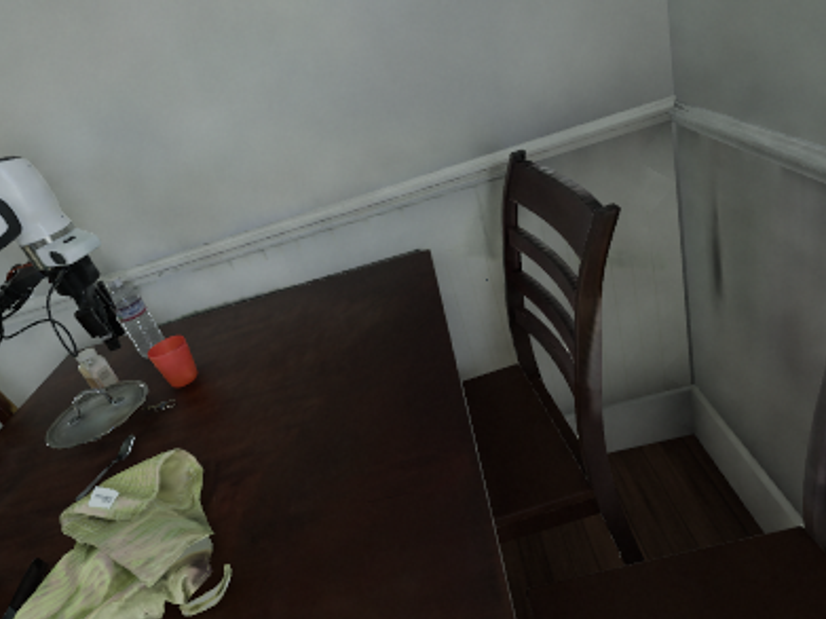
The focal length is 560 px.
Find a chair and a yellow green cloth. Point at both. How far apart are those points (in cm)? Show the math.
Chair: pixel (573, 467), depth ≈ 102.6 cm
Yellow green cloth: pixel (121, 529), depth ≈ 71.9 cm
Offset across the image ≈ 68.4 cm
Depth offset = 102.6 - 71.9 = 30.7 cm
Total distance = √(offset across the image² + depth offset²) = √(68.4² + 30.7²) = 75.0 cm
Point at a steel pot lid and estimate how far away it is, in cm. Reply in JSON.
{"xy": [83, 417], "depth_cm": 105.0}
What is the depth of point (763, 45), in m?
0.849
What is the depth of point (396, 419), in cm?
82.4
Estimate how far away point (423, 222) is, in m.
1.326
